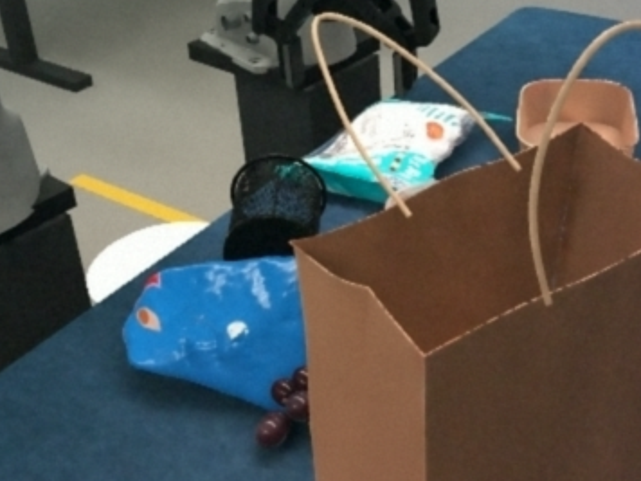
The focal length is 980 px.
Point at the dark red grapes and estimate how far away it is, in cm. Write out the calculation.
Position in the image: (297, 388)
Edge pixels: (273, 448), (302, 365)
Apparent span = √((302 - 273)² + (448 - 365)²) = 88 px
Real span ≈ 6.1 cm
Distance from the camera = focal length × real span / apparent span = 980 × 6.1 / 88 = 67.9 cm
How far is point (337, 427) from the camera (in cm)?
53.4
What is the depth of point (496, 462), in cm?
48.6
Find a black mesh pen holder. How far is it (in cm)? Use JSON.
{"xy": [260, 242], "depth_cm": 83.6}
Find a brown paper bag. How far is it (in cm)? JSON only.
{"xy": [456, 427], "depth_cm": 45.1}
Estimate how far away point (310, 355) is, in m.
0.53
